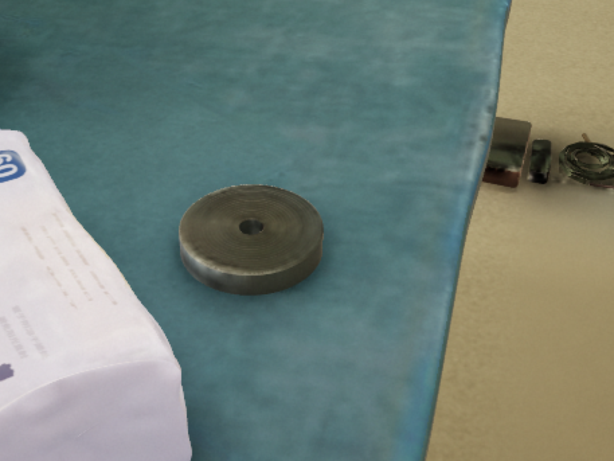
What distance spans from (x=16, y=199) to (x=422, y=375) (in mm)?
235

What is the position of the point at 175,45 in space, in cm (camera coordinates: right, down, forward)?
(-10.7, -15.0, 82.3)

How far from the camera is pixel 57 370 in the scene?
1.427ft

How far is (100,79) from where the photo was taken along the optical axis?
2.557ft

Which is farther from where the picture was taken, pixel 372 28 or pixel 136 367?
pixel 372 28

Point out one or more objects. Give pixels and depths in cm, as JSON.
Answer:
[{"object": "black round disc", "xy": [251, 219], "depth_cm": 62.1}]

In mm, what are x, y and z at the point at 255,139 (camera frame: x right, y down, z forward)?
(-36, -65, 719)

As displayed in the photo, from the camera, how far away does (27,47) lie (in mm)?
817

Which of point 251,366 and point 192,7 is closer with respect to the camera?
point 251,366

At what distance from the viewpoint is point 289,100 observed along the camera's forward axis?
2.494 ft

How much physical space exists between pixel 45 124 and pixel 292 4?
261 mm

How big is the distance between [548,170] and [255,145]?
1322 millimetres

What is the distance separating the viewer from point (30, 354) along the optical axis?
44.0cm

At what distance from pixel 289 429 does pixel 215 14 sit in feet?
1.50

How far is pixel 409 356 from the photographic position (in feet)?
1.83

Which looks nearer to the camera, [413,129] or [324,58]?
[413,129]

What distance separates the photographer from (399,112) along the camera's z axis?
0.75m

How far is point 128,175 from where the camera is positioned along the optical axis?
683mm
